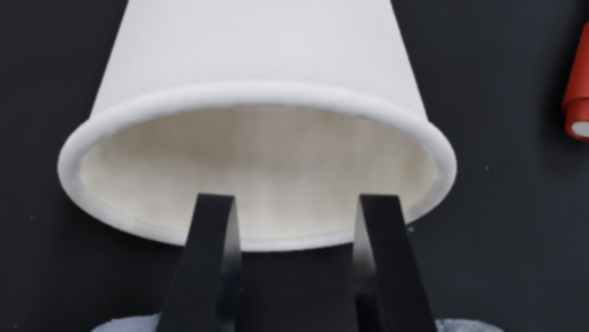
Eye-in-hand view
**Question:** Tell me whether the jaws would still fall short of the spot at <29, 73> once pushed 4 centimetres along their axis. Answer yes or no.
**Answer:** Yes

**Question:** Is the spot at <12, 232> inside 7 centimetres of the manipulator's finger tips? Answer yes or no.
**Answer:** No

**Question:** In which direction and by how much should the end effector translate sideways to align with the spot at <29, 73>?
**Answer:** Left 9.6 centimetres

**Question:** For the next grasp on the spot at <96, 172>, shift left or shift right?
**Answer:** Left

**Question:** With 6 centimetres more along my pointing direction, would I still be short of the spot at <96, 172>? Answer yes or no.
**Answer:** No

